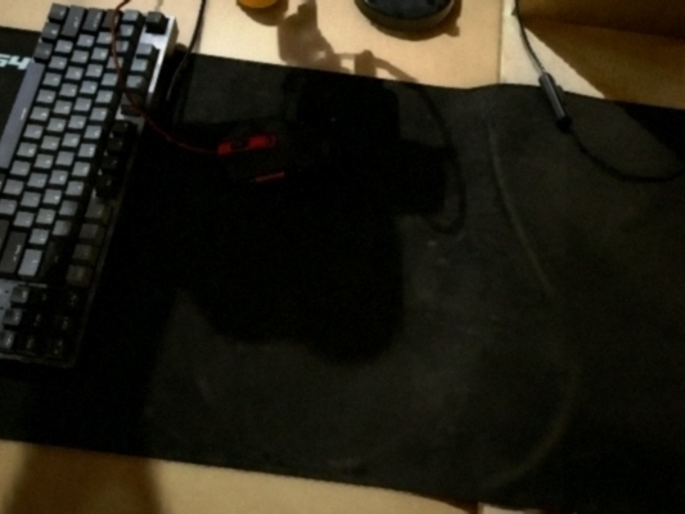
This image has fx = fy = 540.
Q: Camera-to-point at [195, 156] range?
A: approx. 545 mm
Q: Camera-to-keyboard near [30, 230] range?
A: approx. 490 mm
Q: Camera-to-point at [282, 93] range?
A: approx. 569 mm
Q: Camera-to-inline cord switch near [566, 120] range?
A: approx. 525 mm
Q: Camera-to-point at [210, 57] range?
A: approx. 581 mm
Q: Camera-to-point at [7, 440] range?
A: approx. 465 mm
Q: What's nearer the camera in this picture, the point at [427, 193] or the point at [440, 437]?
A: the point at [440, 437]
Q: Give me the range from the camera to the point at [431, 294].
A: approx. 502 mm
